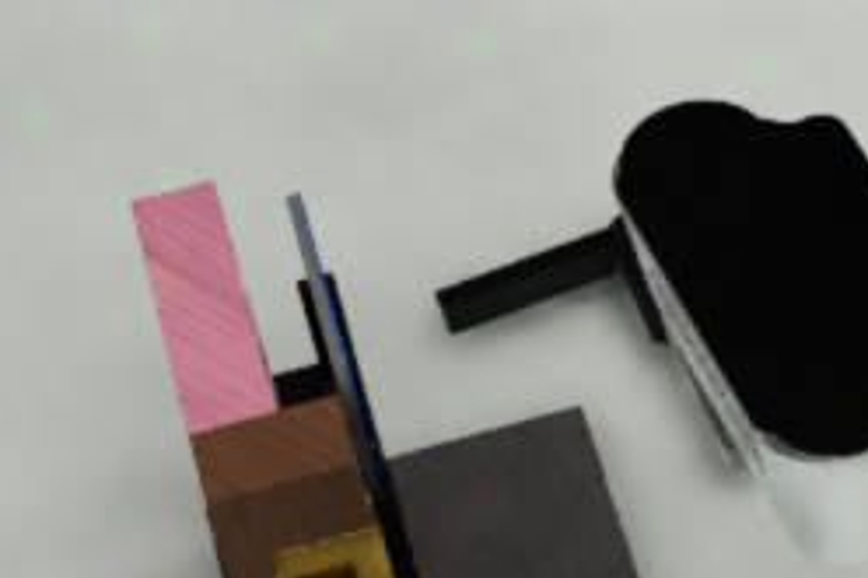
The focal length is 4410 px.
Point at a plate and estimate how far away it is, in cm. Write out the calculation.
Location: (358, 436)
Opposite edges: (292, 193), (375, 490)
Size in pixels = sqrt((375 - 292)**2 + (490 - 193)**2) = 308 px
Physical size ~ 7.9 cm
Depth = focal length * physical size / size in pixels = 4410 * 7.9 / 308 = 113.1 cm
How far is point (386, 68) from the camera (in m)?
1.336
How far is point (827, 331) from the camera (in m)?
0.833
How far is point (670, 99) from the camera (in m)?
1.316
